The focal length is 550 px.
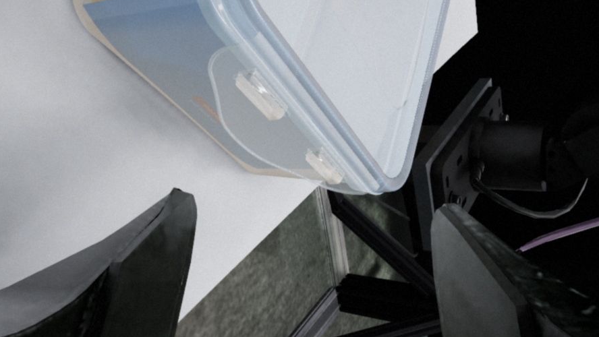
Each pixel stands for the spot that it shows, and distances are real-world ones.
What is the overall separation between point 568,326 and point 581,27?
1461 millimetres

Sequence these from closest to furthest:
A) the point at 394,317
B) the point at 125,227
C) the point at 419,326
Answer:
the point at 125,227
the point at 419,326
the point at 394,317

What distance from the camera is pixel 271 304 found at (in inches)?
52.10

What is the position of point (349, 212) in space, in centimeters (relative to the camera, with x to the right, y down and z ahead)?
(13.1, 11.7, 147.1)

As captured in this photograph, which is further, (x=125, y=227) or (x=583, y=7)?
(x=583, y=7)

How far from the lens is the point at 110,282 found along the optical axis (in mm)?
94

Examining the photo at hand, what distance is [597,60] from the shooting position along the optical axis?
138.1 centimetres

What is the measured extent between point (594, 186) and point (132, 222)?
1777 mm

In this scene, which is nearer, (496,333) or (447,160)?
(496,333)

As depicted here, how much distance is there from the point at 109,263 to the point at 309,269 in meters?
1.39

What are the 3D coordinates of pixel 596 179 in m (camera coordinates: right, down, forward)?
(0.233, 0.009, 0.435)

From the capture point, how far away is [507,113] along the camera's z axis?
61.46 inches

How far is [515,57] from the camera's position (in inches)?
56.88

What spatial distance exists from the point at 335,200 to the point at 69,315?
140.5 cm

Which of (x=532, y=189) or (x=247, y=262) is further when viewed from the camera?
(x=247, y=262)

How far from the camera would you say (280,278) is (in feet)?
4.44

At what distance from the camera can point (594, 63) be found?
1.39 metres

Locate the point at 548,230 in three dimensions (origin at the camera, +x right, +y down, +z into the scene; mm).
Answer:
(805, 200, 1796)

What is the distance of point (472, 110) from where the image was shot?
0.52m

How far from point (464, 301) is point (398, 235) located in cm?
189.7

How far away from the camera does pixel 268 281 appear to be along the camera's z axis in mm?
1311

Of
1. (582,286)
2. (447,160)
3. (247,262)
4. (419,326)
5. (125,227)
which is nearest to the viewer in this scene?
(125,227)

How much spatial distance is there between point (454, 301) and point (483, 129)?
390 millimetres
